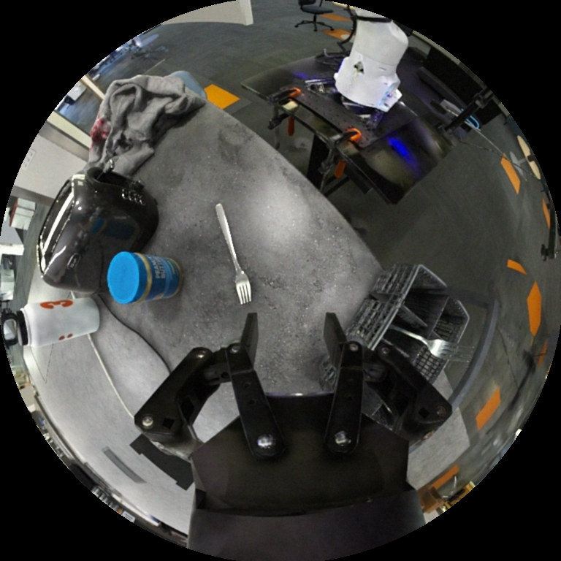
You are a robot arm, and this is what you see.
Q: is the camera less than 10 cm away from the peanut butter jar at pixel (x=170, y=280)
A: no
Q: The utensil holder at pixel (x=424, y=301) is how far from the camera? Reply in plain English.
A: It's 25.1 cm away.
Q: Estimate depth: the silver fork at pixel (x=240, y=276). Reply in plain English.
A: It's about 32.6 cm away.
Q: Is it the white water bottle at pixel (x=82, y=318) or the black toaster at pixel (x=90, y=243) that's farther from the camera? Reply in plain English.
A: The farther one is the white water bottle.
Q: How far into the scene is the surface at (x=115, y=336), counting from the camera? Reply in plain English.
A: 33.7 cm from the camera.
